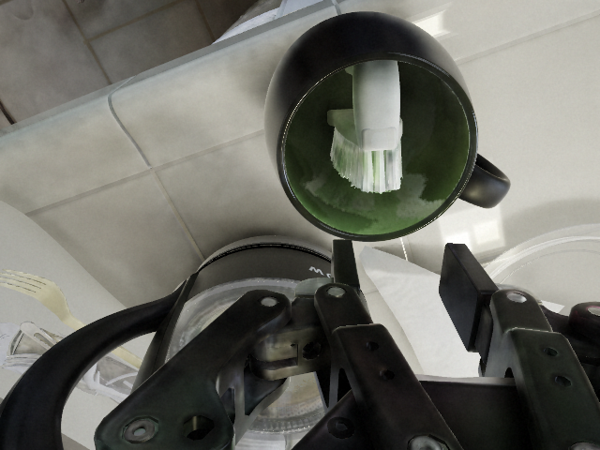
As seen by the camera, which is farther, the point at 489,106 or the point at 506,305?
the point at 489,106

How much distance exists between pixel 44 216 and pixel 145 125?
114mm

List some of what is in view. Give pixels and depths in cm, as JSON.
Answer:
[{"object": "cream fork", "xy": [50, 291], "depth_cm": 37.0}]

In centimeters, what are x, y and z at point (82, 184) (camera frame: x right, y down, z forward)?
(-15.6, -2.9, 32.8)

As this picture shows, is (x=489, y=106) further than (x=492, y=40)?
Yes

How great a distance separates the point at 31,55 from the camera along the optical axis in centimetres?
117.7

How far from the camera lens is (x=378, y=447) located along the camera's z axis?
0.076m

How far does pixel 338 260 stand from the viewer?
0.149 metres

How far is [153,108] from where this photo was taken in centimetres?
29.3

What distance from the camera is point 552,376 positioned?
0.087 meters

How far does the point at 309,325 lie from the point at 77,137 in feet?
0.826

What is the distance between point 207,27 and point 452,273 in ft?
3.743

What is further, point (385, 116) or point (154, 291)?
point (154, 291)

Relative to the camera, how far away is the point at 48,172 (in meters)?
0.321

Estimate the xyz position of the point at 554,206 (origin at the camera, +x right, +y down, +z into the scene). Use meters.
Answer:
(0.185, -0.013, 0.333)

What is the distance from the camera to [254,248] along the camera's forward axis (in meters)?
0.324

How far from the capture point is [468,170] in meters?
0.201

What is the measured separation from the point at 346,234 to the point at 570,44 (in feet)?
0.624
